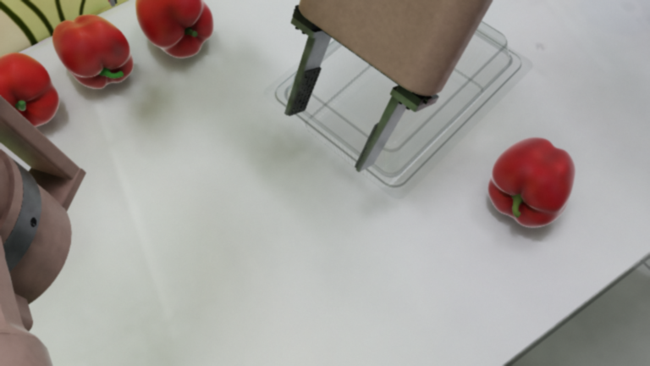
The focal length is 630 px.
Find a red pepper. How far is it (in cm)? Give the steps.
Location: (92, 63)
Endpoints: (80, 15), (105, 86)
Apparent size = √((105 - 80)² + (86 - 15)²) = 75 px
True size ≈ 7.9 cm
Depth = focal length × true size / apparent size = 630 × 7.9 / 75 = 66.4 cm
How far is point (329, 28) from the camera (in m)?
0.528
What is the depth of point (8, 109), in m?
0.269
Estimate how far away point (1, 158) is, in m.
0.270
